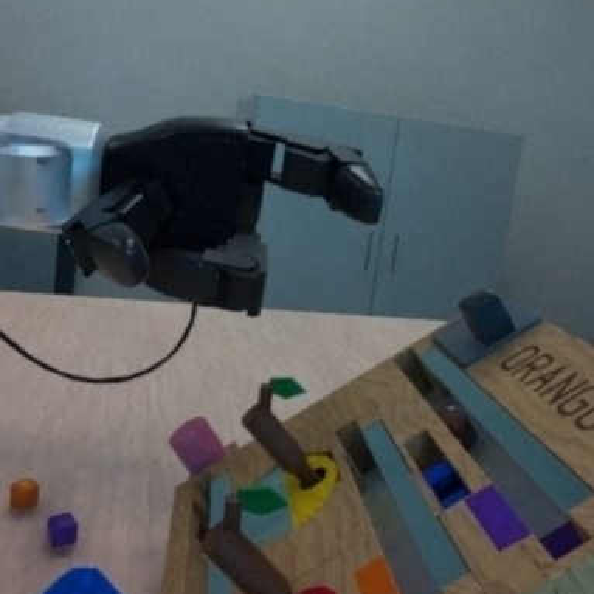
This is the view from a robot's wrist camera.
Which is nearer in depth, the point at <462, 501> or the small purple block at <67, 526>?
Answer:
The point at <462, 501>
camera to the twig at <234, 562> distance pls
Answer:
182 millimetres
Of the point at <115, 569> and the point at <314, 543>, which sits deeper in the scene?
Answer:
The point at <115, 569>
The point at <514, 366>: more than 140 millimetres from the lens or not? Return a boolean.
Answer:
True
